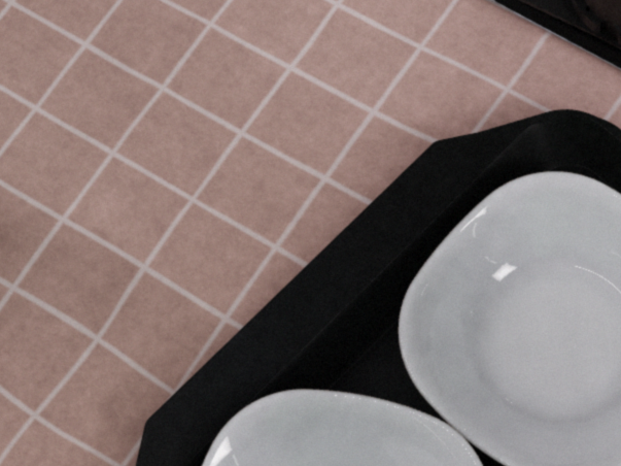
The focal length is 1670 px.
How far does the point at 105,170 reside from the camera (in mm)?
798

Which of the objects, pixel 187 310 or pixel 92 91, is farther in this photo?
pixel 92 91

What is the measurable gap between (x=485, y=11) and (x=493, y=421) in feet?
0.689

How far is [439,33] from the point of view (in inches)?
31.52

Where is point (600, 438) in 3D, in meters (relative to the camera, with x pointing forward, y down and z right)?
(0.695, 0.086, 0.121)

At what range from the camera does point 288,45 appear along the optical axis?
809 mm

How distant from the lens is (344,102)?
2.604ft

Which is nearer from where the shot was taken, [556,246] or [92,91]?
[556,246]

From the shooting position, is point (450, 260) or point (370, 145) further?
point (370, 145)

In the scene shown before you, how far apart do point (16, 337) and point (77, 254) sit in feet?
0.155

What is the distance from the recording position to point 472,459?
68.3cm

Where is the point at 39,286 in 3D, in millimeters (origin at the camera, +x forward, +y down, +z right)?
(780, 24, -125)

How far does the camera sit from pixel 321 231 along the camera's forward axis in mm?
770

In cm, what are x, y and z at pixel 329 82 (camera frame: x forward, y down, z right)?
(79.9, -7.2, 0.9)

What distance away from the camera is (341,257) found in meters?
0.738

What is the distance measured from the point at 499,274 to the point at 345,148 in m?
0.102

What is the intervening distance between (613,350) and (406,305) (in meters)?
0.093

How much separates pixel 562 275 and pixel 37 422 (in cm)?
24.3

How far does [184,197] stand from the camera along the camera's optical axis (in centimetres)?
78.7

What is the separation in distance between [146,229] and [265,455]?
13.3cm

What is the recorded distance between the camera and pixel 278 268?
2.515 ft
